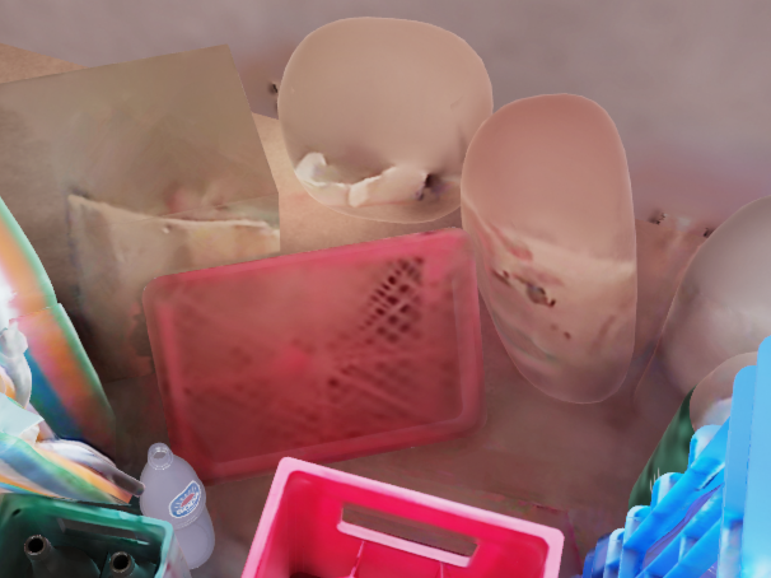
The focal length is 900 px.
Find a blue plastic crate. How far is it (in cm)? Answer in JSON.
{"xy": [751, 548], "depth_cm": 53.8}
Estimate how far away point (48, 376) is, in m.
1.03
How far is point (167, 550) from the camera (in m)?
0.99
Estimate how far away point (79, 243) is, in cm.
116.2
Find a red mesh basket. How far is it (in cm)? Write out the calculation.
Position in the image: (297, 326)
Edges: (158, 385), (480, 331)
Size in the image = √((480 − 158)² + (385 − 331)²) = 326 px
Actual size ≈ 48.3 cm
Depth = focal length × actual size / size in the image = 900 × 48.3 / 326 = 133.3 cm
